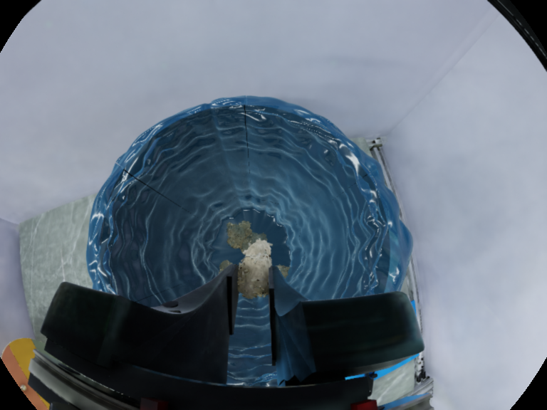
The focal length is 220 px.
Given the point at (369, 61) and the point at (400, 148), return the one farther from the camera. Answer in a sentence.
Out of the point at (369, 61) and the point at (400, 148), the one further from the camera is the point at (400, 148).

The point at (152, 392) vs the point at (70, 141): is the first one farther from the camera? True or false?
False

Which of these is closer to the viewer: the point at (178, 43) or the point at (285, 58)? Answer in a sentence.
Of the point at (178, 43) and the point at (285, 58), nearest the camera position is the point at (178, 43).

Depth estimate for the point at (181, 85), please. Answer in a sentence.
Looking through the camera, the point at (181, 85) is about 21.8 cm away.

